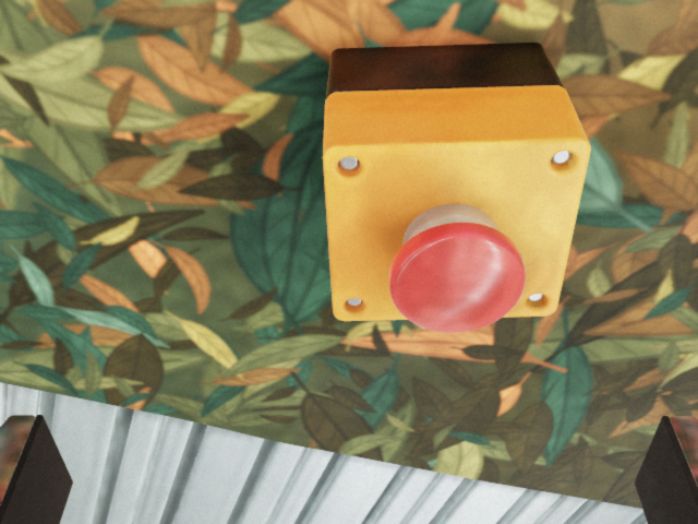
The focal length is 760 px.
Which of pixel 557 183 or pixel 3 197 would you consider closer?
pixel 557 183

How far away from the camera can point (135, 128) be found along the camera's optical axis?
0.924 ft

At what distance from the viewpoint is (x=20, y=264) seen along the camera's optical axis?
0.328m

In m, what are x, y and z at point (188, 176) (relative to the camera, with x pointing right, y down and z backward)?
(-0.063, -0.033, -0.295)

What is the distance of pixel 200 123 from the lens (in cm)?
28.0

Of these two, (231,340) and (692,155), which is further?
(231,340)

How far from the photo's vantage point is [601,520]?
47.1 centimetres

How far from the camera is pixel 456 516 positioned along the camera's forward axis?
1.537 feet

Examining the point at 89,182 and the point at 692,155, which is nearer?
the point at 692,155

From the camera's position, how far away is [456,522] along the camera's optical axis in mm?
473

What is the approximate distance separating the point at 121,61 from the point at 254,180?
0.066 m

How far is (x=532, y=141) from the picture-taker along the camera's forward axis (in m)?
0.211

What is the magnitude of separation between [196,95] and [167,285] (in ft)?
0.323

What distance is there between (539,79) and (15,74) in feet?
0.591

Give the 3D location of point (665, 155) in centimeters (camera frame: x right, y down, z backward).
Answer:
(11.6, -3.9, -27.7)

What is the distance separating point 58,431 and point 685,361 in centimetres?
32.5

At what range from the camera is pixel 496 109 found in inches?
8.80
